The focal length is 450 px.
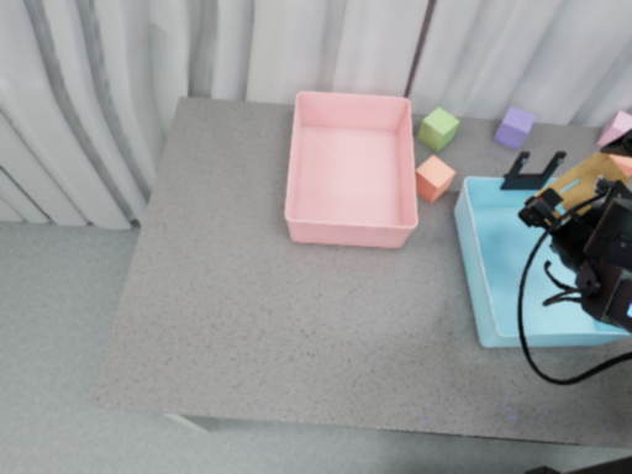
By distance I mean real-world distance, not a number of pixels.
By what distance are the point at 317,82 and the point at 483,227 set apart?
522 mm

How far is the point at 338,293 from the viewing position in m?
0.880

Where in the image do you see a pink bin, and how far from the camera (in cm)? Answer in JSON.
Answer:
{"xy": [340, 141], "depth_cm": 105.5}

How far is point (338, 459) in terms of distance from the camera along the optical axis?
56.07 inches

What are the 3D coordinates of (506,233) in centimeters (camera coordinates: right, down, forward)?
(40.1, -0.7, 95.1)

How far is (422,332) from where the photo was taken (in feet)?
2.780

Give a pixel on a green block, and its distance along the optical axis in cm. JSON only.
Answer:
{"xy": [441, 127], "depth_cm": 101.1}

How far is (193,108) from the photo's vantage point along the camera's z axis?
109.7 centimetres

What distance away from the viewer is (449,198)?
0.994 m

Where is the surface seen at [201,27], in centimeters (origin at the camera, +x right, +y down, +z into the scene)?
(-24.8, -45.4, 98.0)

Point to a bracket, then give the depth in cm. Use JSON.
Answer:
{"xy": [523, 182], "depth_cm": 89.3}

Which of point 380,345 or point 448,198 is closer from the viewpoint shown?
point 380,345

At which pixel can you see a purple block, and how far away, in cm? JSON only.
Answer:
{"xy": [519, 120], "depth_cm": 102.8}

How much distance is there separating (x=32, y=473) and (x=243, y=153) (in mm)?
1201

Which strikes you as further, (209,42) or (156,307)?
(209,42)

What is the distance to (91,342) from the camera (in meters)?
1.575

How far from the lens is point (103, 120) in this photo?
4.030 ft

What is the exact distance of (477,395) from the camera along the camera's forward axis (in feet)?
2.612

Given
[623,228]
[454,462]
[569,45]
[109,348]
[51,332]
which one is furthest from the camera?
[51,332]

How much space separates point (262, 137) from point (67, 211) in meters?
1.011

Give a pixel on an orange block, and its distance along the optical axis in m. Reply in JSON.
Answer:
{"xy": [437, 178], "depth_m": 0.944}

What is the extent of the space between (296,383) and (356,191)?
422 mm
